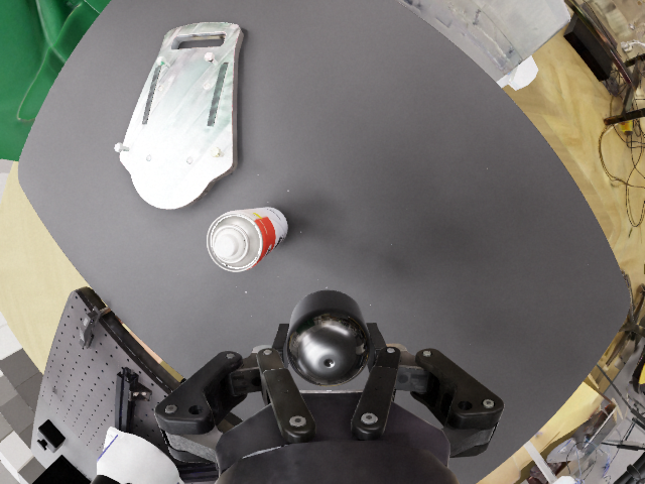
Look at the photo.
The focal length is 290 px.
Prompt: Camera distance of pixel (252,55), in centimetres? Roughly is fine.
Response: It's 34 centimetres away.

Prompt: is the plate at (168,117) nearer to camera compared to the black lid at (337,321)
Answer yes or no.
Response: no

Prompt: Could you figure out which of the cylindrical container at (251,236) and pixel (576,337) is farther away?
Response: Looks like pixel (576,337).

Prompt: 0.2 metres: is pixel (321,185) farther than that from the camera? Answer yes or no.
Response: yes

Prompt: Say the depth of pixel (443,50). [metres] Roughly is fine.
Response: Maybe 0.33 metres.

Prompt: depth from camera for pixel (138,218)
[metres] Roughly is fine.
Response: About 0.37 metres.

